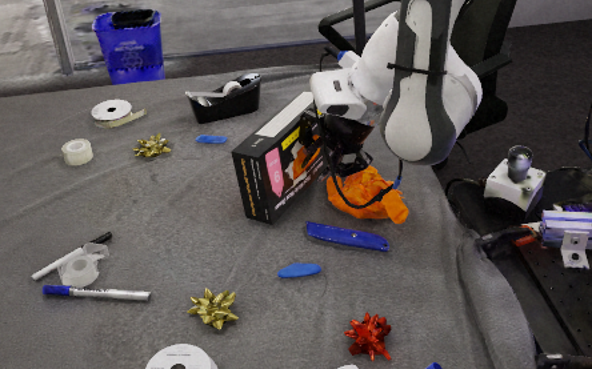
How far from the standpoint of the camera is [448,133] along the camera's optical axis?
2.836ft

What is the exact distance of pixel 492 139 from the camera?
2.596m

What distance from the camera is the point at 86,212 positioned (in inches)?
46.48

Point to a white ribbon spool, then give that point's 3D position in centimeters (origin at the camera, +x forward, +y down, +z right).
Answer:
[172,365], at (86.2, 22.5, -15.4)

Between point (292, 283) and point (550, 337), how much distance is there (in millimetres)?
360

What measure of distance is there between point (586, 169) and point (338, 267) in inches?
19.11

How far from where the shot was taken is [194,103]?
1.359 metres

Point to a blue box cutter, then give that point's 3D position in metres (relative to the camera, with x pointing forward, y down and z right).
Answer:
(376,240), at (1.073, 0.087, 0.125)

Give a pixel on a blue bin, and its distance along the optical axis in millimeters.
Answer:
(131, 56), 2729 millimeters

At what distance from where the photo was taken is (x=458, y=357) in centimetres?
90.2

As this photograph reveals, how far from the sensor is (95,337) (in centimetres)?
95.6

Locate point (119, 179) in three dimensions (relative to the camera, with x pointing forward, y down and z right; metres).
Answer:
(1.255, -0.010, -0.325)

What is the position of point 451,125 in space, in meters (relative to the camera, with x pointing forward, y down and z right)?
(0.870, -0.075, 0.197)

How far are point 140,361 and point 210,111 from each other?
1.974 feet

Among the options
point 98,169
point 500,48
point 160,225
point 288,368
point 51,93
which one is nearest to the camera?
point 288,368

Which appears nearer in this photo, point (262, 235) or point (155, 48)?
point (262, 235)

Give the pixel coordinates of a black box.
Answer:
(271, 200)

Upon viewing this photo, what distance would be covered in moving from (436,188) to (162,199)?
48.0 centimetres

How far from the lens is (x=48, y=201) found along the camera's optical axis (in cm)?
120.5

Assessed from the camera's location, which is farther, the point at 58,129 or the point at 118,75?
the point at 118,75

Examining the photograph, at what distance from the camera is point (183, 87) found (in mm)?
1532
